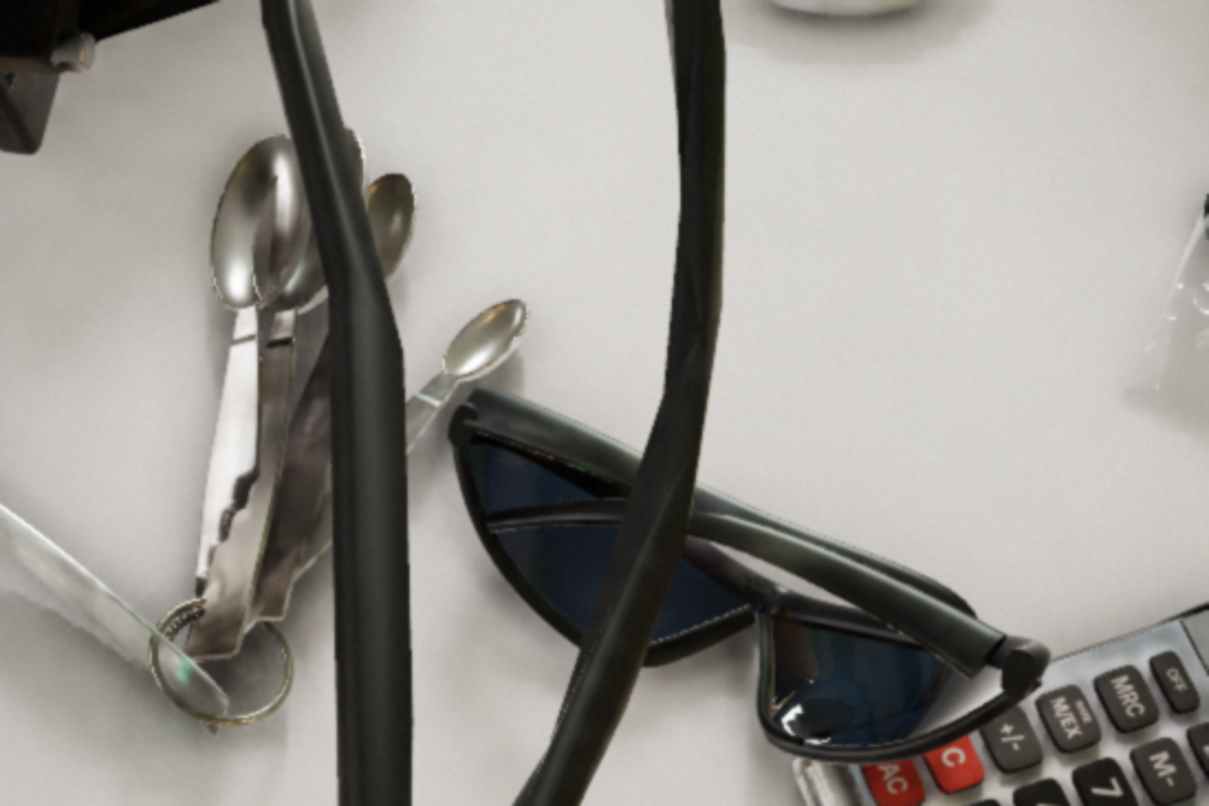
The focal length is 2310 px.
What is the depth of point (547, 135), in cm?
58.1
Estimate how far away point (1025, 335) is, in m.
0.565
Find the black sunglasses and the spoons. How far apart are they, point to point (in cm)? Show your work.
Black sunglasses: at (906, 677), depth ~ 49.4 cm
Spoons: at (271, 470), depth ~ 51.6 cm
Gap across the image ~ 14.5 cm
Depth gap = 51.6 - 49.4 = 2.2 cm
Straight-line distance = sqrt(gap across the image**2 + depth gap**2) = sqrt(14.5**2 + 2.2**2) = 14.7 cm
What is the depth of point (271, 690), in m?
0.509
